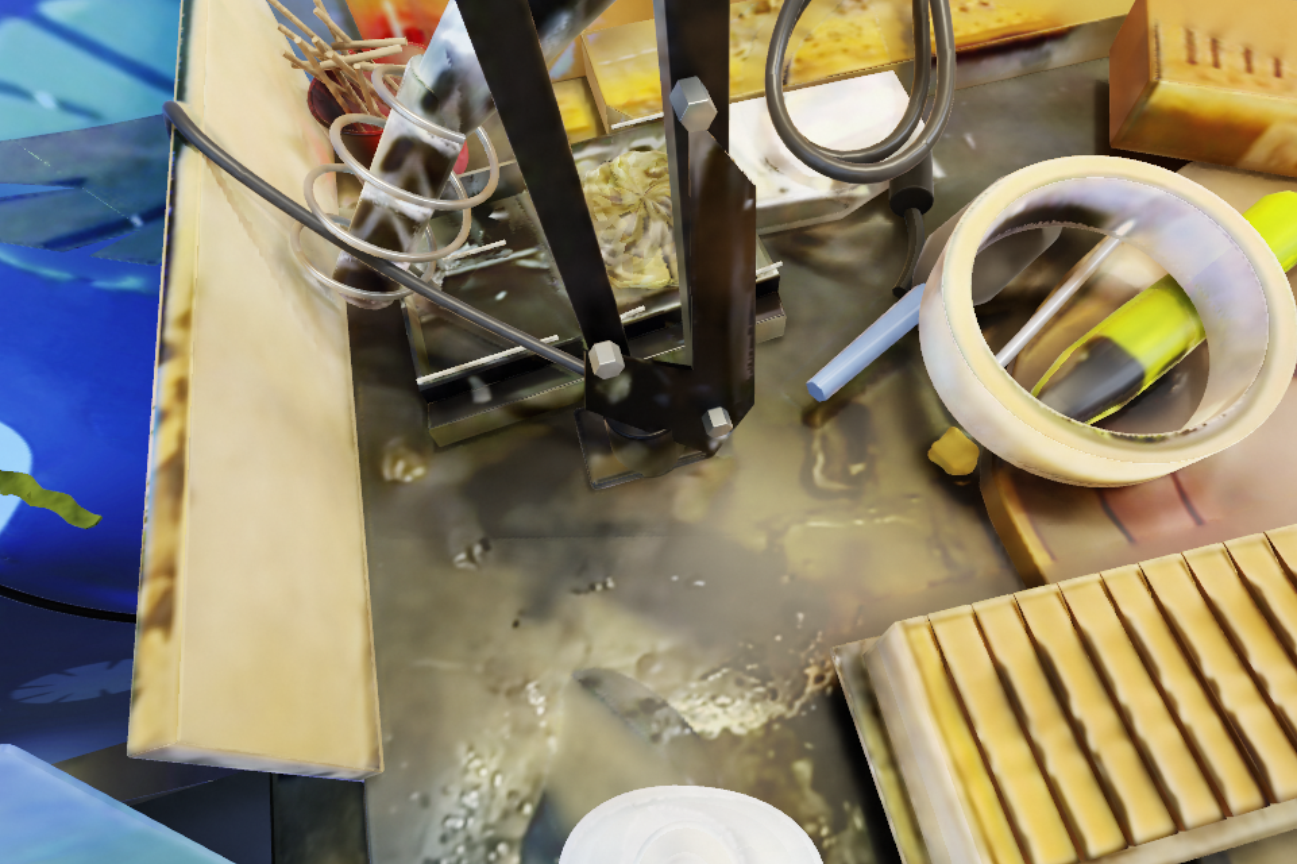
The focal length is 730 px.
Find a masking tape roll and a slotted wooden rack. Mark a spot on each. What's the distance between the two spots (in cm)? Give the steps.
Masking tape roll: pixel (1193, 238), depth ≈ 21.2 cm
Slotted wooden rack: pixel (1216, 752), depth ≈ 14.1 cm
Gap in the image plane ≈ 12.5 cm
Depth gap = 21.2 − 14.1 = 7.1 cm
Distance = √(gap in the image plane² + depth gap²) = √(12.5² + 7.1²) = 14.4 cm
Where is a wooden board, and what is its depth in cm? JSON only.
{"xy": [265, 361], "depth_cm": 18.4}
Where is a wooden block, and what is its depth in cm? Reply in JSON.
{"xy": [1273, 118], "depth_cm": 25.2}
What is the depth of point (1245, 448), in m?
0.217
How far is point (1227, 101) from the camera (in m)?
0.251
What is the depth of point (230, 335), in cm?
16.9
